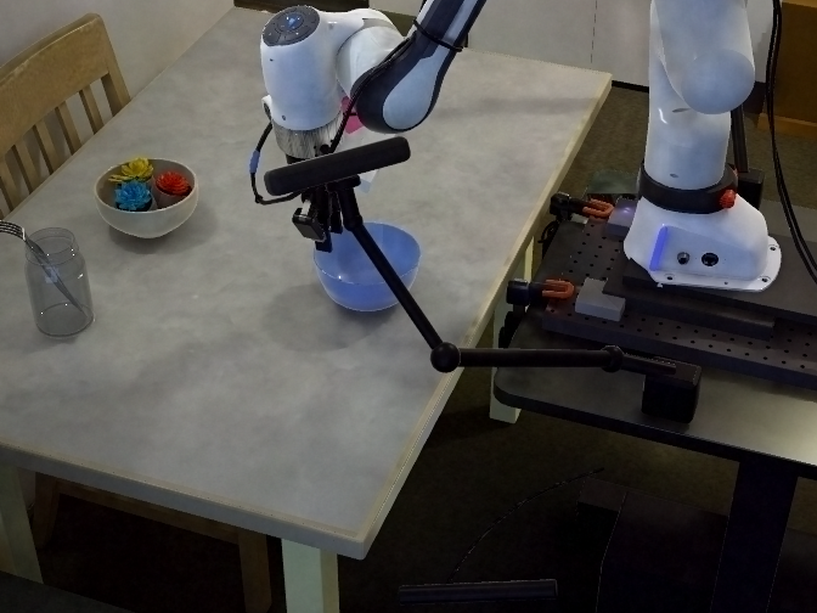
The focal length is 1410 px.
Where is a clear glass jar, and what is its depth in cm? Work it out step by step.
Location: (57, 293)
Endpoints: (48, 227), (67, 338)
Size in the image = √((67 - 48)² + (338 - 227)²) = 113 px
True size ≈ 15.1 cm
Distance = focal length · true size / size in the image = 1410 · 15.1 / 113 = 188.4 cm
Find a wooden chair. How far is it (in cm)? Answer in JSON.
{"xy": [51, 74], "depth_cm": 229.0}
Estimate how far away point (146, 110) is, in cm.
239.6
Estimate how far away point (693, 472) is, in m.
2.81
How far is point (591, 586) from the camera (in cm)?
256.2
